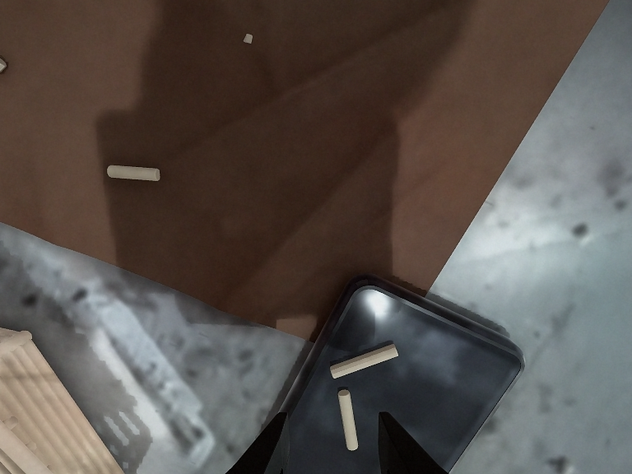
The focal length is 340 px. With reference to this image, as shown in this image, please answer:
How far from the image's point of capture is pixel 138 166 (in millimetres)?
129

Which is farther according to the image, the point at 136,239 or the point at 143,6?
the point at 136,239

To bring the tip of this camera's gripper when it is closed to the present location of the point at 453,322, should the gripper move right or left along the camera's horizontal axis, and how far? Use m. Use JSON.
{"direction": "right", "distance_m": 0.048}

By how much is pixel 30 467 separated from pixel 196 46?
0.152 m

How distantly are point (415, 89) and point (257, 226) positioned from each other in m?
0.076

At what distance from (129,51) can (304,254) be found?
0.316ft

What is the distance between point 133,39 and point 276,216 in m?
0.079

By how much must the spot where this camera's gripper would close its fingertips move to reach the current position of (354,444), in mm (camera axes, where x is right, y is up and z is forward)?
(10, -26, 35)

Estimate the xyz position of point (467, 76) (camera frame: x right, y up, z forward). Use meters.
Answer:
(0.054, 0.057, 0.121)

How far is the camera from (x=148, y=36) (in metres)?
0.118

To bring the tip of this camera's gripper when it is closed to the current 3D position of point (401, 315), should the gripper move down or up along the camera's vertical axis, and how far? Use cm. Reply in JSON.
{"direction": "up", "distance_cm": 2.9}

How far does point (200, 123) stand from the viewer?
0.124 m

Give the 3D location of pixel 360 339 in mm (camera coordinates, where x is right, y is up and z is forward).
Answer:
(17, -40, 133)

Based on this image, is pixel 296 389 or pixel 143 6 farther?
pixel 296 389

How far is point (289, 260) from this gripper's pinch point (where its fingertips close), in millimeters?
59

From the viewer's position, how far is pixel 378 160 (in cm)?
12.3

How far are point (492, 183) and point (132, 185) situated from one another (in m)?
0.139

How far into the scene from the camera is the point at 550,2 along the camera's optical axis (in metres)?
0.116

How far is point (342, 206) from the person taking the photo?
12.7 centimetres

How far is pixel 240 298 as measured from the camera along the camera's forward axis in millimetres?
136

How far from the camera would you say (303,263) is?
0.135 m

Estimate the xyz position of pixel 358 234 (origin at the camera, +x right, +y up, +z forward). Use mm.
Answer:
(17, 1, 132)

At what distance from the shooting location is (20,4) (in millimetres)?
118

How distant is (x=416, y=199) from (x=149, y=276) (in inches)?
4.41
